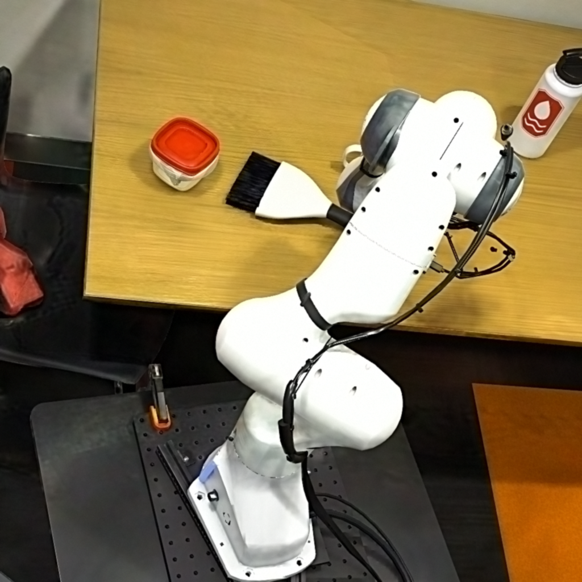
If you stretched a string from the red lunchbox lid at (189, 159) straight to the white brush at (281, 198), how long would it be in meters? -> 0.19 m.
For this image, determine the depth of the white water bottle at (528, 138). In meters, please. -> 2.32 m.
Depth to the point at (153, 535), please. In meters, please. -> 1.61 m.
Please compare the point at (278, 302) and the red lunchbox lid at (189, 159) and say which is nearer to the camera. -> The point at (278, 302).
Please tell me the depth of the white brush at (281, 198) as seen from the camera. In meters, please. -> 2.08 m.
I need to know: is the point at (420, 108) nearer the camera than the point at (543, 336) is? True or false? -> True.
If I'm looking through this camera, how far away is the point at (299, 105) in meters? -> 2.28 m.
